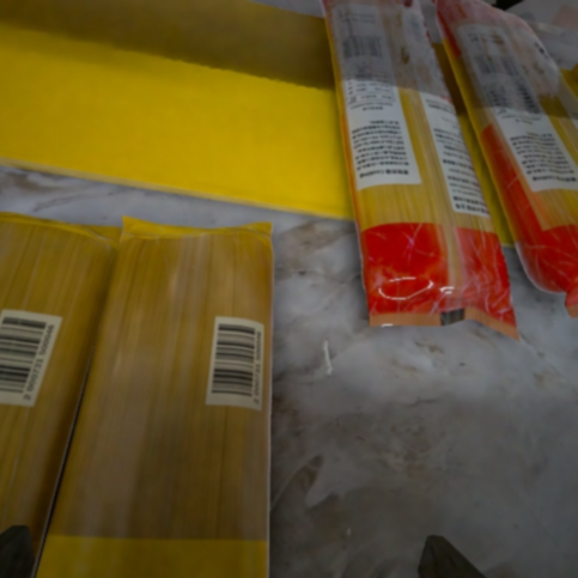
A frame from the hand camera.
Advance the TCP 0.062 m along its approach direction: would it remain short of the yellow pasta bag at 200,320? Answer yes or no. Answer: Yes
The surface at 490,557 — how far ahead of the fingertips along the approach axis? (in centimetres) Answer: 5.0 cm from the fingertips.
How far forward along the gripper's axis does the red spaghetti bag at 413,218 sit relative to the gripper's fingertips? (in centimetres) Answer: About 14.4 cm along the axis.
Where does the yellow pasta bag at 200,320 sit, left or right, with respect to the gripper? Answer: Going by the photo, left.
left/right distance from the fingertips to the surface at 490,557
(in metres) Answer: About 0.105 m to the right, I think.
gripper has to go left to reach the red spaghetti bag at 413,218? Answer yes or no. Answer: No
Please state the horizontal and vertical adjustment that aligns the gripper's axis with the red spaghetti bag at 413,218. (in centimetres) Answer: It's 8.8 cm to the right and 5.5 cm up in the gripper's frame.
